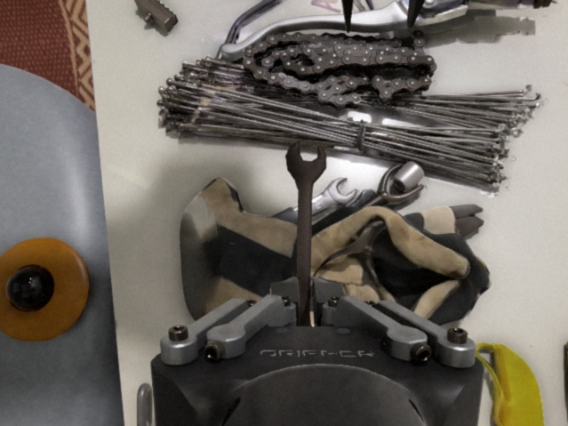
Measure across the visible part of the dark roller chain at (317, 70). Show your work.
True size ≈ 15.8 cm
Opposite edges: (245, 72), (435, 69)
Apparent size = √((435 − 245)² + (72 − 69)²) = 190 px
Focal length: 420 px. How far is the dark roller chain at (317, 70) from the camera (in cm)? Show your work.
Depth = focal length × true size ÷ apparent size = 420 × 15.8 ÷ 190 = 34.9 cm
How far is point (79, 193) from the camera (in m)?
0.414
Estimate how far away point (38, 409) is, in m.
0.374
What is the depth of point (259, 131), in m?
0.348
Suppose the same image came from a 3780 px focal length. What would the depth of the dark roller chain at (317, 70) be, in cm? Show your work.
Depth = focal length × true size ÷ apparent size = 3780 × 15.8 ÷ 190 = 314.3 cm
